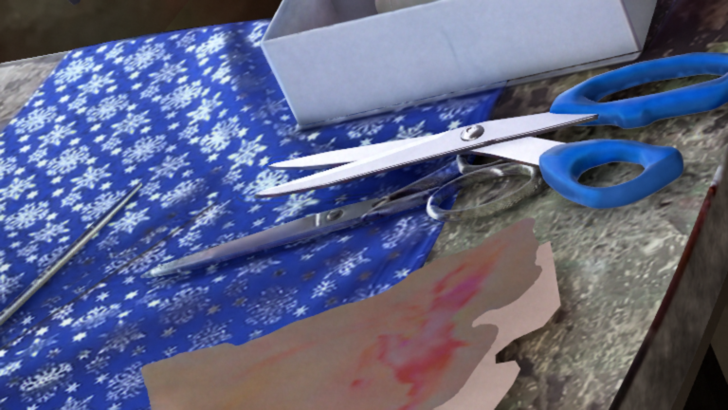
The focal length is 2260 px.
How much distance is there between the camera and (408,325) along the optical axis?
0.873m

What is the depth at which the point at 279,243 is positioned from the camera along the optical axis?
3.369 ft

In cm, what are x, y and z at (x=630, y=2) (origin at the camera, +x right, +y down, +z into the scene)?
(12.3, -9.3, 104.0)

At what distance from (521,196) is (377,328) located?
12.6cm

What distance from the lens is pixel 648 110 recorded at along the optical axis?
0.980m

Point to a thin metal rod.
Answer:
(11, 306)

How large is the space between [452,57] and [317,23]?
10.9cm

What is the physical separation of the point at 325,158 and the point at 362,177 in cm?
3.6

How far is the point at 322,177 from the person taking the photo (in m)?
1.037

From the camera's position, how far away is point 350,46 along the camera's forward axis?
1085 millimetres

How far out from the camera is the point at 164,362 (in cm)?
92.3

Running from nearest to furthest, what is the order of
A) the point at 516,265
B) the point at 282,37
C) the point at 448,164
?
the point at 516,265 → the point at 448,164 → the point at 282,37

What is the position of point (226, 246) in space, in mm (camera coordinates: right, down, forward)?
(-64, 19, 1042)

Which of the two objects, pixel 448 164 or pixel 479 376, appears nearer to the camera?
pixel 479 376

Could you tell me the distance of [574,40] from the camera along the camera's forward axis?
1050mm

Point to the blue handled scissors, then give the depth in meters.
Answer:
(514, 139), 1.006 meters

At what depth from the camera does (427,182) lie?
3.333 ft

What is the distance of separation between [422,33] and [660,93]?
0.137m

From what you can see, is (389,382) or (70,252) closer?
(389,382)
